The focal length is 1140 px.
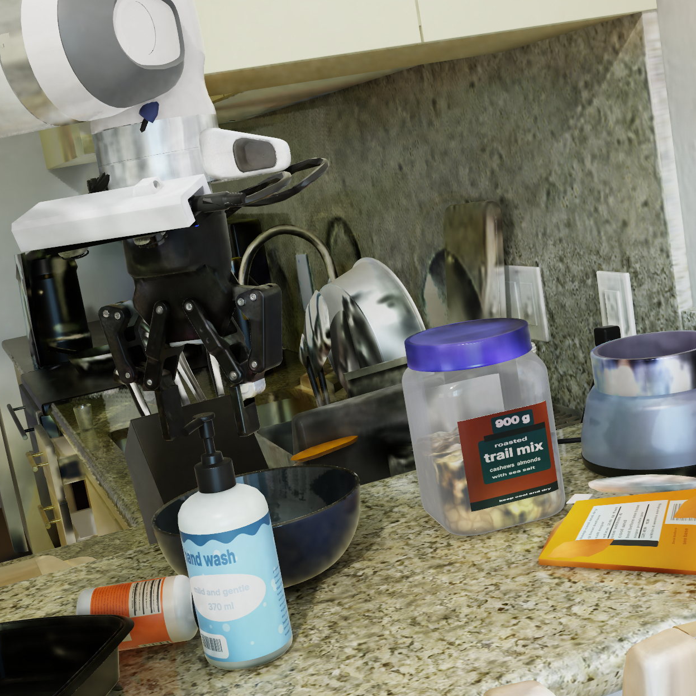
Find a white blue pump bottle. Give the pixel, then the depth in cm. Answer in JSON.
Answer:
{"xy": [243, 565], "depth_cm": 80.3}

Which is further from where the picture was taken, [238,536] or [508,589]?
[508,589]

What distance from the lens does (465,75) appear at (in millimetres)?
1682

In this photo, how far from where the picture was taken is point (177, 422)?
836mm

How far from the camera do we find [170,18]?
2.345ft

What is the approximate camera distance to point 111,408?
2.50 metres

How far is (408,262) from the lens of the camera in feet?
6.66

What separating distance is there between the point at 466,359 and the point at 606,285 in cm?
52.5

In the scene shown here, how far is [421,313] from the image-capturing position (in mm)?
2026

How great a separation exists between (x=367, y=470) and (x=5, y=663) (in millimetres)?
601

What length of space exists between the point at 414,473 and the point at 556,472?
23.8 cm

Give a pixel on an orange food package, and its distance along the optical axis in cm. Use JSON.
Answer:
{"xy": [656, 528], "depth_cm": 87.2}

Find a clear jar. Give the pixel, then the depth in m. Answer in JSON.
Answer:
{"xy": [503, 482], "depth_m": 0.998}

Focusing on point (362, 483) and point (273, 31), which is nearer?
point (273, 31)

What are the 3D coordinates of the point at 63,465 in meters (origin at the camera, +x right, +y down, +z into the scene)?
(-0.613, 0.252, 2.448)

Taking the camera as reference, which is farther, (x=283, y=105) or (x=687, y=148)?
(x=283, y=105)

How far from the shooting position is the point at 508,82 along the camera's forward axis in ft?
5.15

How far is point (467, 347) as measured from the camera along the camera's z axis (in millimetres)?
979

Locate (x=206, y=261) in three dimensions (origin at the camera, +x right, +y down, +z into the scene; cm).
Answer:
(-9.7, -5.9, 77.5)

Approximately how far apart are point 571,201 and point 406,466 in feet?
1.37
